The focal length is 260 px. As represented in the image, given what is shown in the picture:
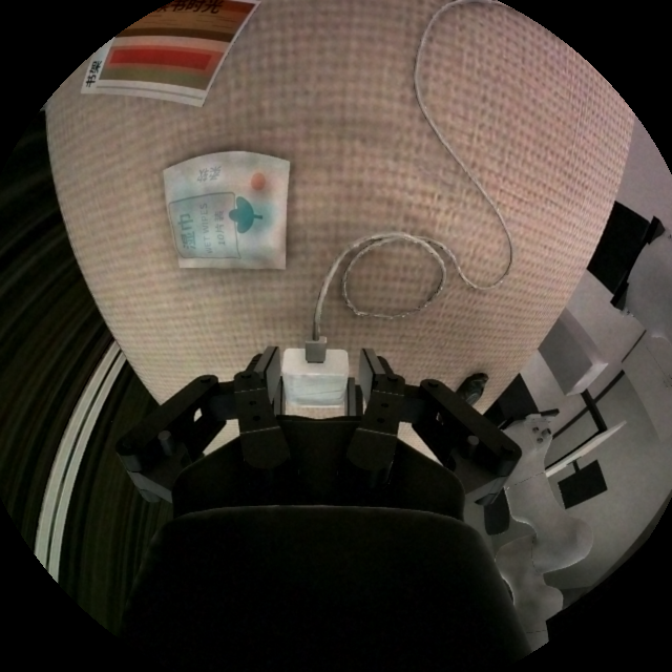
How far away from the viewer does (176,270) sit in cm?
20.2

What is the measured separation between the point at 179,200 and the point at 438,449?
0.722 feet

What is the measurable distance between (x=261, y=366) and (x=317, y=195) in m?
0.129

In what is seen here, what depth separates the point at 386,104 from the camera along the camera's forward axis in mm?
121

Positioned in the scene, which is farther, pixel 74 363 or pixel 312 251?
pixel 74 363

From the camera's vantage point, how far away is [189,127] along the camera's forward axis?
11.9cm

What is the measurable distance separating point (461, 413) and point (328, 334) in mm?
190

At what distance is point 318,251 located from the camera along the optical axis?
20.2cm

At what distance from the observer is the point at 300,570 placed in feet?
0.061

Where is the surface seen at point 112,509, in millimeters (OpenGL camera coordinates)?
(-409, -319, -263)

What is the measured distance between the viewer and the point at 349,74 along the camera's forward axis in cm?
10.5

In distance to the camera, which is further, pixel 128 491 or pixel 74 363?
pixel 128 491

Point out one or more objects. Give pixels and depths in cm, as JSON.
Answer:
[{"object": "cable plug", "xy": [313, 353], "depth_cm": 18.9}, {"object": "white charger block", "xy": [298, 381], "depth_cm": 19.6}, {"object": "white cable", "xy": [328, 278], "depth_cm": 15.1}]

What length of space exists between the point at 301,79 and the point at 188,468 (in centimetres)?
21.2

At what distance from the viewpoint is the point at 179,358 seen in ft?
0.939

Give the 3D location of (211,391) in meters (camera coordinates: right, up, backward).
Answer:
(-0.053, -0.023, -0.099)

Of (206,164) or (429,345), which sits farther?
(429,345)

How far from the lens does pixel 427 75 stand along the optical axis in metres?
0.101
